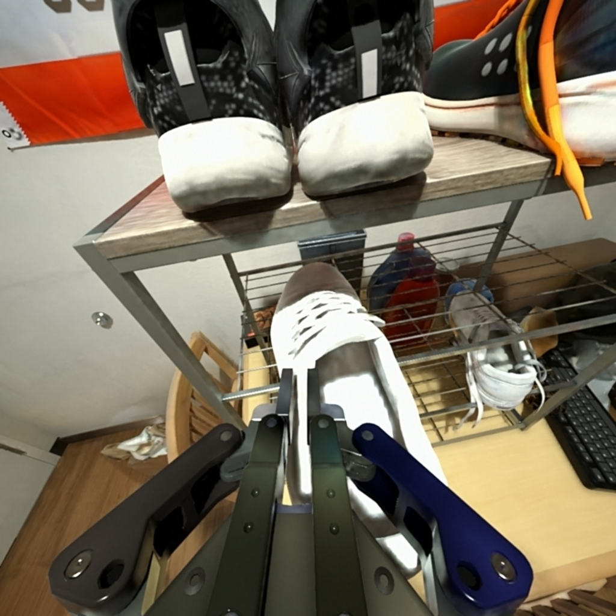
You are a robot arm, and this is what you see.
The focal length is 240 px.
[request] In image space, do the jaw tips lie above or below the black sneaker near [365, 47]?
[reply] below
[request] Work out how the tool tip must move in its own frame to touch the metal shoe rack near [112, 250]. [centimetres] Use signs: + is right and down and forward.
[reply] (-12.0, -7.6, 3.3)
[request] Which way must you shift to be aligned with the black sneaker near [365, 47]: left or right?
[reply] right
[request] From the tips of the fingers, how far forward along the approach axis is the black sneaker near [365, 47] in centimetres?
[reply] 1.8
